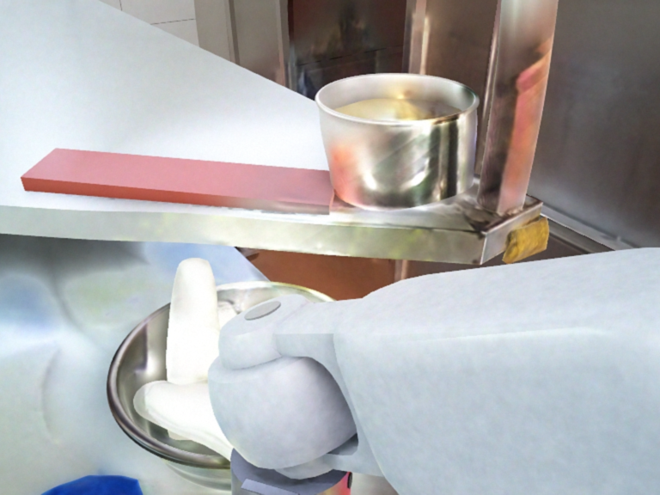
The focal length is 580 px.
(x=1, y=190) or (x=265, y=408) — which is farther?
(x=1, y=190)

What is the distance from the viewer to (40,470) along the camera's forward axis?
0.69m

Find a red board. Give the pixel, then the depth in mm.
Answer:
[273, 190], 470 mm

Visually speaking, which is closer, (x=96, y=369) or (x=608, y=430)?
(x=608, y=430)

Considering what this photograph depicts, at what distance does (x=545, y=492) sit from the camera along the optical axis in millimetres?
217

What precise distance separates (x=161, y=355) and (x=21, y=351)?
0.824 feet

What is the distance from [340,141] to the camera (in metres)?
0.45

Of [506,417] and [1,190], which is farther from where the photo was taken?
[1,190]

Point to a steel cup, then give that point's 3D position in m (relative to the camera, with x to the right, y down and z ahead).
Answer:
[362, 125], at (0.024, -0.091, 0.435)

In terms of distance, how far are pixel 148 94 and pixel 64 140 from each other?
0.530 ft

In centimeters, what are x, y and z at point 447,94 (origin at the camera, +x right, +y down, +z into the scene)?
(10.0, -13.0, 49.5)

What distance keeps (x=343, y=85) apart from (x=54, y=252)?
82.6 cm

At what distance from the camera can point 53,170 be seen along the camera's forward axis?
1.619 ft

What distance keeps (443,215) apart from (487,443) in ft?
0.79

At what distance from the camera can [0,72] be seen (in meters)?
0.80

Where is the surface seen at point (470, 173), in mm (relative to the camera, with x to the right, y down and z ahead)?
(115, -61, 477)

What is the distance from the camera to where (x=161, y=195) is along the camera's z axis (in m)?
0.47

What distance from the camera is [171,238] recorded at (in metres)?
0.47

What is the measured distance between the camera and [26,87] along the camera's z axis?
29.23 inches
